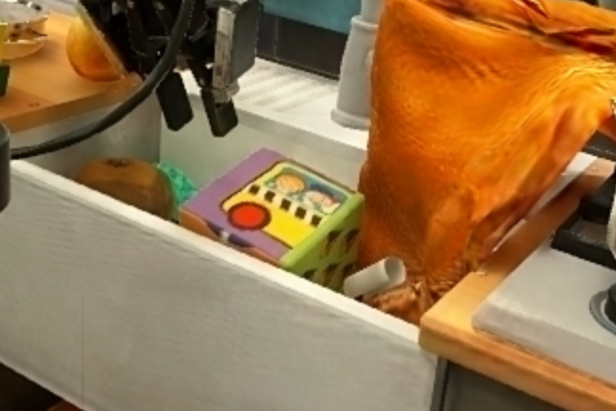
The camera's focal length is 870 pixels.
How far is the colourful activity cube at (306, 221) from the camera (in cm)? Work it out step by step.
Physical size ≈ 9.4 cm
Endpoints: (212, 182), (359, 244)
Size in the image = √((359 − 212)² + (244 − 182)²) = 160 px
Distance = focal length × physical size ÷ size in the image = 870 × 9.4 ÷ 160 = 51.1 cm
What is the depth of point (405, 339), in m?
0.411
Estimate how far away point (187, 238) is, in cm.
47.5
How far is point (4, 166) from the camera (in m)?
0.206
